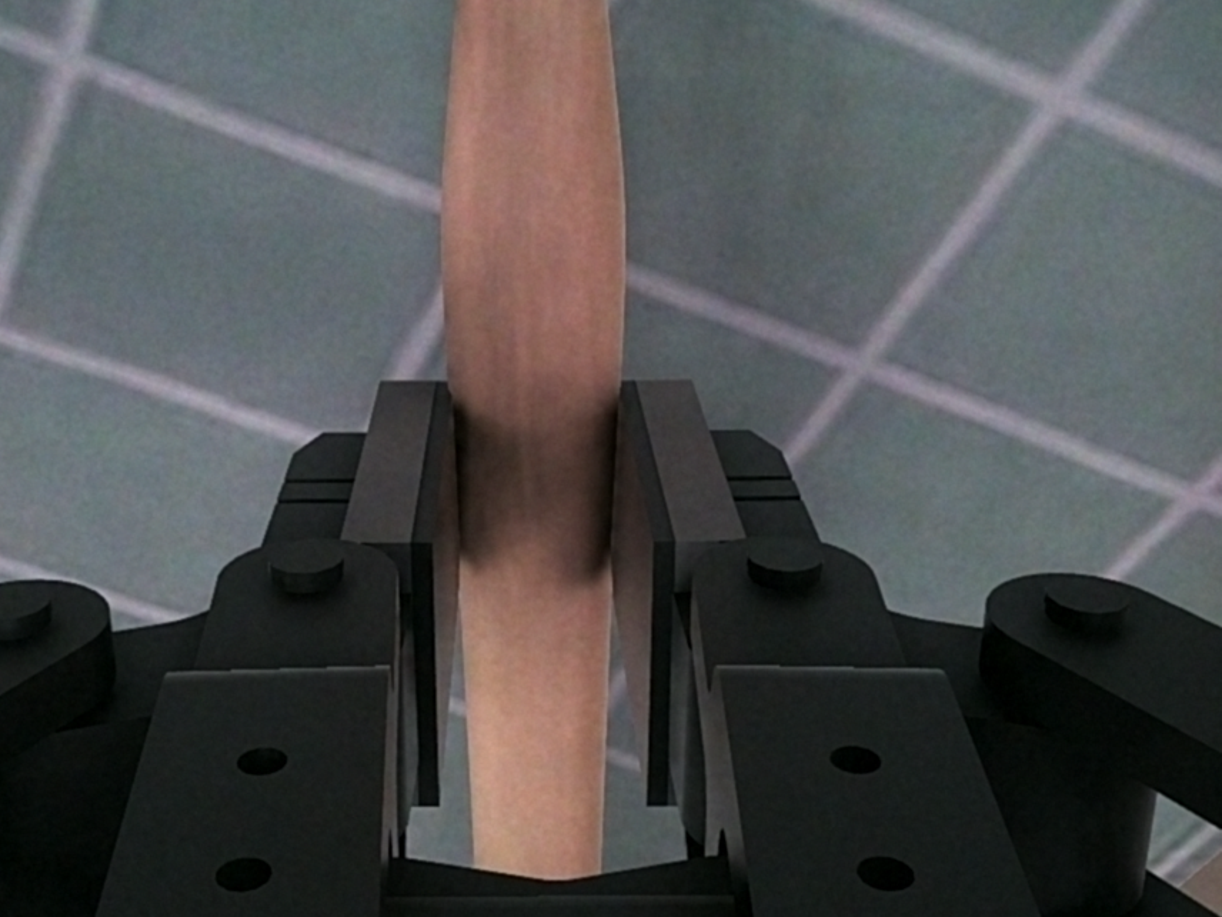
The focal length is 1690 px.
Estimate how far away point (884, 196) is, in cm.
17.8
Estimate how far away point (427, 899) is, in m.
0.083
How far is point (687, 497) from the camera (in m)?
0.126
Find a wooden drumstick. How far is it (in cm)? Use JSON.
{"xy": [543, 789], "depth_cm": 17.9}
